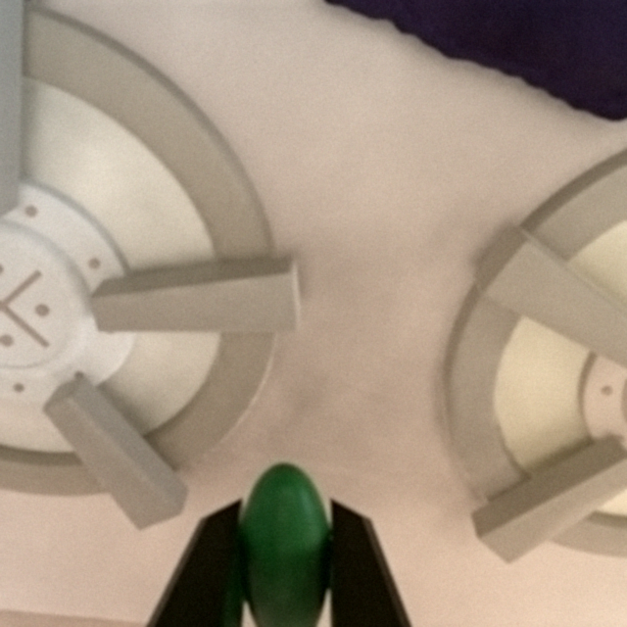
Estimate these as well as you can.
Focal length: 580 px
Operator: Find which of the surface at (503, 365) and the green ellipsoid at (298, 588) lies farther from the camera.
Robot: the surface at (503, 365)
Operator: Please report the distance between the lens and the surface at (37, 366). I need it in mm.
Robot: approx. 144 mm
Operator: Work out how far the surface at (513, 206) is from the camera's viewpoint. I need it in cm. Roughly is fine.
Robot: approx. 13 cm
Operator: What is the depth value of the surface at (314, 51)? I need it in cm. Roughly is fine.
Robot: approx. 12 cm
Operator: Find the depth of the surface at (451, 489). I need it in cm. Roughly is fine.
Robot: approx. 17 cm
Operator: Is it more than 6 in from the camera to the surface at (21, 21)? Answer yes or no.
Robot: no
